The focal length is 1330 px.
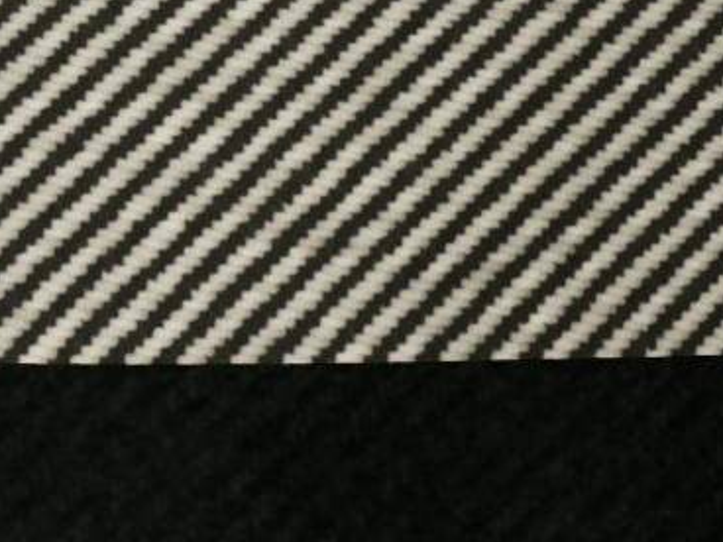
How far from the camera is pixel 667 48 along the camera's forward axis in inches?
5.09

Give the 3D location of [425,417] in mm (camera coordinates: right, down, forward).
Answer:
(6, 14, 126)

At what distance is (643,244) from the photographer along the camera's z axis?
0.419 ft

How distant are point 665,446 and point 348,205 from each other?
1.49 inches

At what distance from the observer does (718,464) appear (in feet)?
0.421

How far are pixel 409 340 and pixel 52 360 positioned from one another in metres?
0.034

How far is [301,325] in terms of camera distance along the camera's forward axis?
0.125m

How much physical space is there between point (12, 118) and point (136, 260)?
18 mm

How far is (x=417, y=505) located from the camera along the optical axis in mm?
126

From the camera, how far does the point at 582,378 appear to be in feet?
0.416

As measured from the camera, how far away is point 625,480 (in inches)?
5.02

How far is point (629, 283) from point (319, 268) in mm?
29

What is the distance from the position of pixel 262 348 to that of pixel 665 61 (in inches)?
1.87

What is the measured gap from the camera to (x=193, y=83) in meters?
0.126

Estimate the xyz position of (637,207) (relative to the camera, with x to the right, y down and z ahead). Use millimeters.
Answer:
(26, -6, 128)

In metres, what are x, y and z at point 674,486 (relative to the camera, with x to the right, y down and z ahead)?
(0.030, 0.020, 0.128)

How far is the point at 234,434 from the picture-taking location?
0.408 ft
